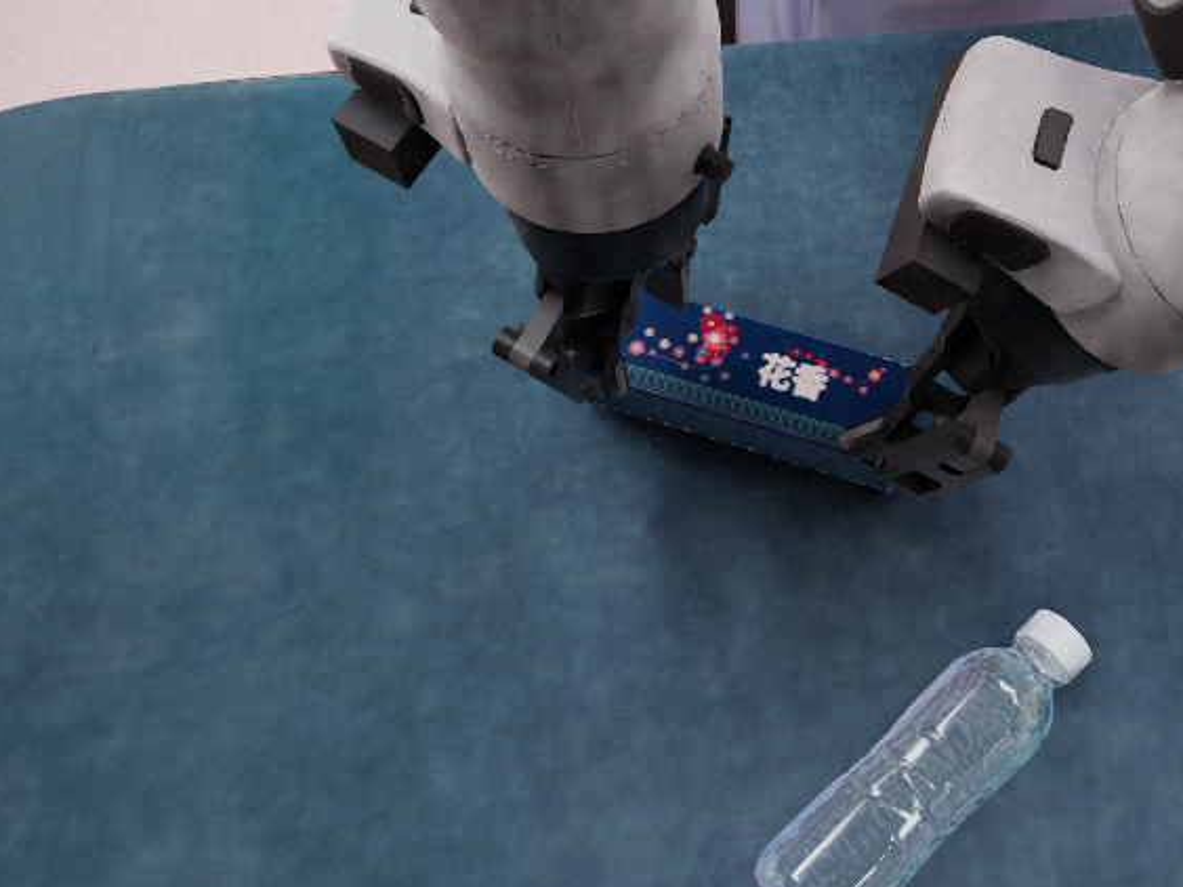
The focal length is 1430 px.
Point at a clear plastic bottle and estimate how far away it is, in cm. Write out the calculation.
Location: (852, 824)
Endpoints: (877, 744), (957, 824)
Apparent size = sqrt((957 - 877)^2 + (824 - 744)^2) = 113 px
Real size: about 4.8 cm
Depth = focal length * real size / apparent size = 1430 * 4.8 / 113 = 60.7 cm
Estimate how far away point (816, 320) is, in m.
0.737
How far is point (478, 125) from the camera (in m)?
0.429
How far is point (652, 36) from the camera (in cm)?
38.8
